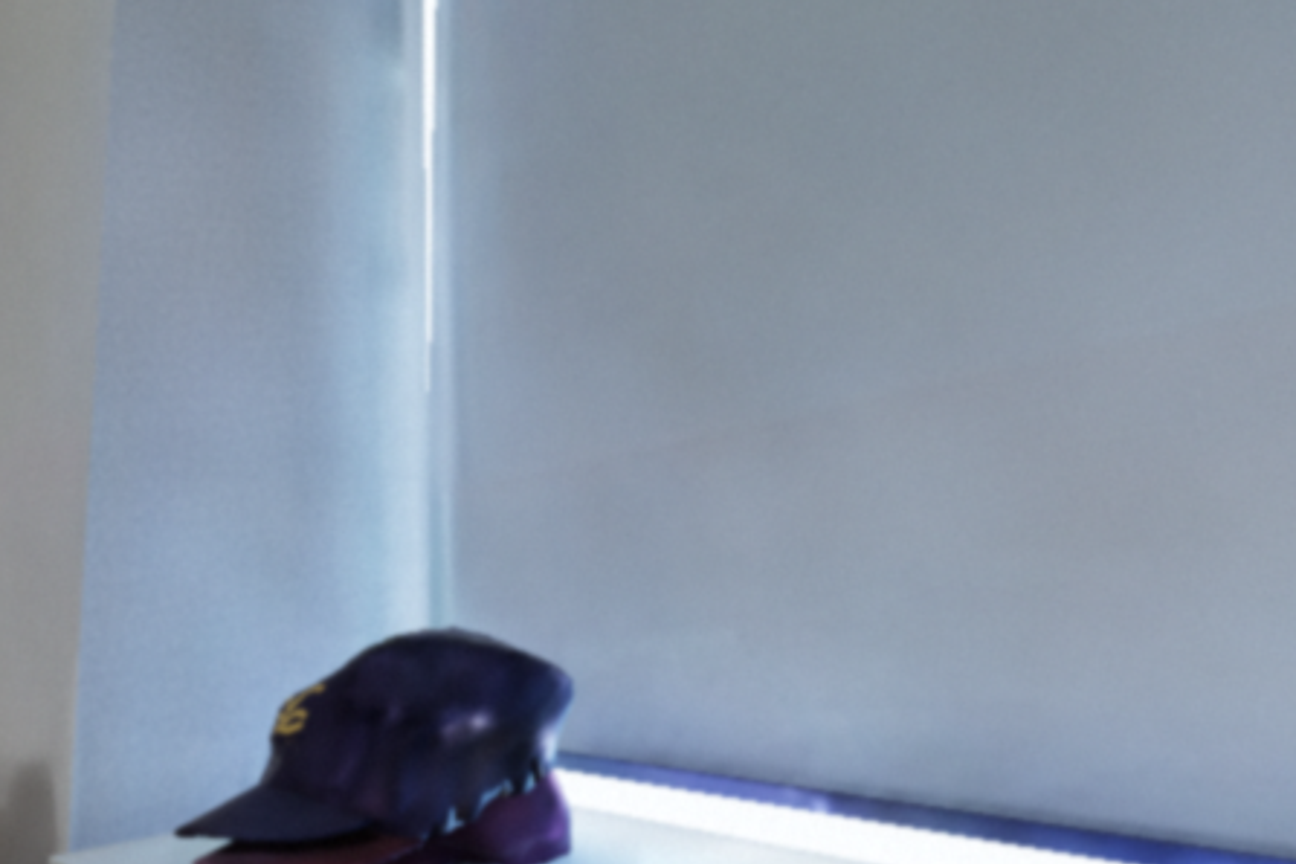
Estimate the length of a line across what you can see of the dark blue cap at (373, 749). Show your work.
Actual size ≈ 11.7 cm
Opposite edges: (371, 643), (375, 831)
Apparent size = √((375 - 371)² + (831 - 643)²) = 188 px
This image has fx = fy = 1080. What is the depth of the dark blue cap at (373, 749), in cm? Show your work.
Depth = focal length · actual size / apparent size = 1080 · 11.7 / 188 = 67.2 cm
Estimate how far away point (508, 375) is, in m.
1.058
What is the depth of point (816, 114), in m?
0.833
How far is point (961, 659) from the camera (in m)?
0.699
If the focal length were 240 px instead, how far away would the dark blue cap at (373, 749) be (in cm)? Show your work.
Depth = focal length · actual size / apparent size = 240 · 11.7 / 188 = 14.9 cm
